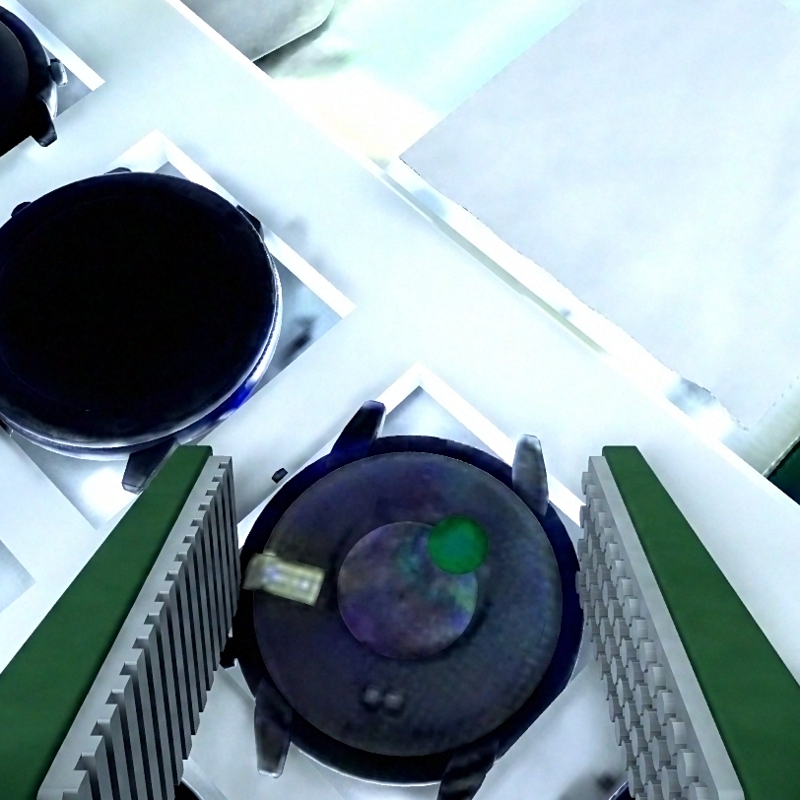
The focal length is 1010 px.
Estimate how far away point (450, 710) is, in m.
0.135
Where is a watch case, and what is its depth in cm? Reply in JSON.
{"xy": [367, 611], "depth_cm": 13.8}
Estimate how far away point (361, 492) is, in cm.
14.7
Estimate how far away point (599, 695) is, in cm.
13.8
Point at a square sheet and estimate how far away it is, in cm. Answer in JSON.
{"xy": [773, 198], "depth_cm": 22.7}
